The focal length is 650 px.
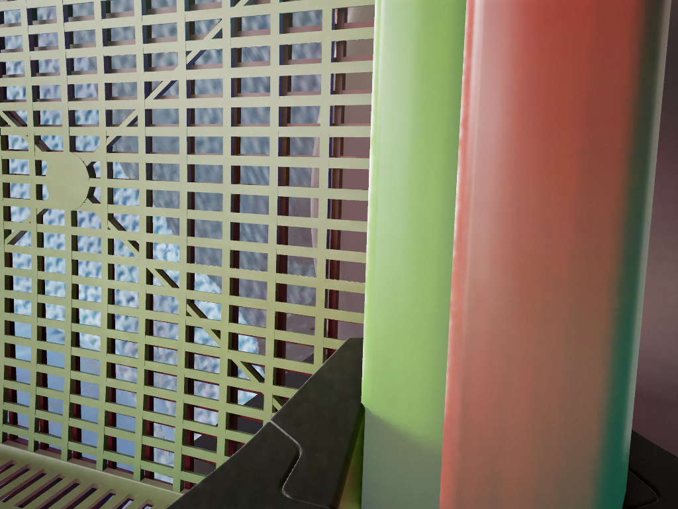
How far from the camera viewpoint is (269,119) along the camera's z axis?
0.48m

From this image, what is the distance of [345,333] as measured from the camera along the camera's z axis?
0.25m

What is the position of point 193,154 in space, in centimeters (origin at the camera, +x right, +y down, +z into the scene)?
(-4.3, -2.9, 19.0)

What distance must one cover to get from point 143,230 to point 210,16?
6.6 cm

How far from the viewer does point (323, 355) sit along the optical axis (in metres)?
0.17

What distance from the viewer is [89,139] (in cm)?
54.0

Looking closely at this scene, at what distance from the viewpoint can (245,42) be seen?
175 mm

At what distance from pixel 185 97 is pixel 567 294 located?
0.509 feet

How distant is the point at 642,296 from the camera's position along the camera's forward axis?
0.186 feet

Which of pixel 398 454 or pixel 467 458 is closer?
pixel 467 458

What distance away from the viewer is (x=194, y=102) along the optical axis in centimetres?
18.5

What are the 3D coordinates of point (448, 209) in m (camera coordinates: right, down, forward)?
(0.012, -0.005, 0.072)

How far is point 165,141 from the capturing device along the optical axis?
0.52 meters

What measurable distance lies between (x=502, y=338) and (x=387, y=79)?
34 millimetres

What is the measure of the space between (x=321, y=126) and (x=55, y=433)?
385 millimetres

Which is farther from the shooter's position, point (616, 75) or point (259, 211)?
point (259, 211)

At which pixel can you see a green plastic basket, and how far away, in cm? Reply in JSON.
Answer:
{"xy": [424, 112], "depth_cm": 7.2}
